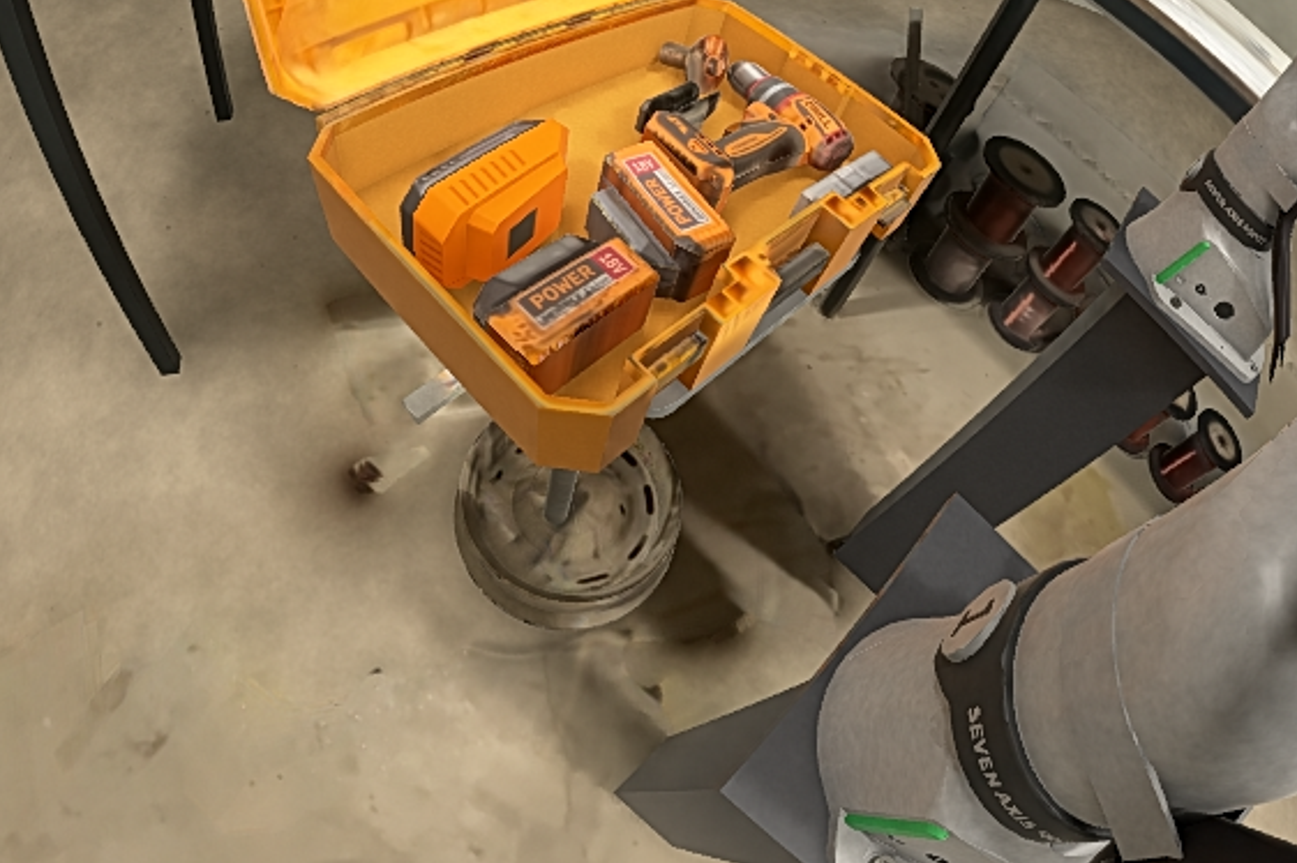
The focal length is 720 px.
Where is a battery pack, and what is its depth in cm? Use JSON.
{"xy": [589, 317], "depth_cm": 45.2}
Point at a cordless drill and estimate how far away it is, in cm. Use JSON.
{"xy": [767, 146], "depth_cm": 62.6}
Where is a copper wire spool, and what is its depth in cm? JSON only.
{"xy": [1175, 474], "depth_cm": 170.7}
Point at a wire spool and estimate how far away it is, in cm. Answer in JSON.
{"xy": [940, 261], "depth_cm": 182.2}
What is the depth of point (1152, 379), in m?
0.716
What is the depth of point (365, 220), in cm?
43.8
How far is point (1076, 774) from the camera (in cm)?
19.4
